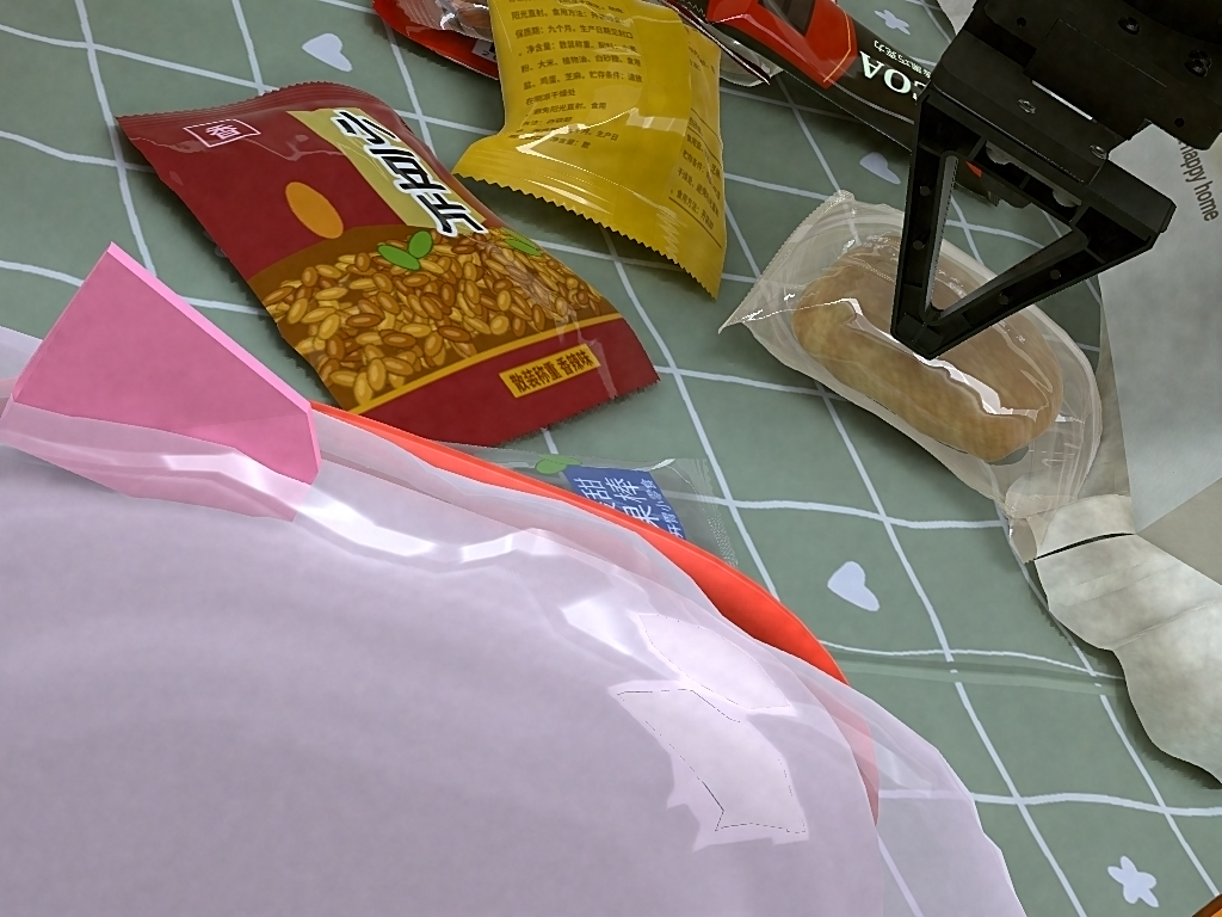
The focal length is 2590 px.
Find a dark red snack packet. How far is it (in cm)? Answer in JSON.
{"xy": [495, 330], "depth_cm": 66.1}
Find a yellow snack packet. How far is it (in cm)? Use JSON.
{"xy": [631, 104], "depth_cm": 72.3}
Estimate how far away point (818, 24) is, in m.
0.824
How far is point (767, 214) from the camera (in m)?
0.791
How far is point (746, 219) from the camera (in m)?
0.782
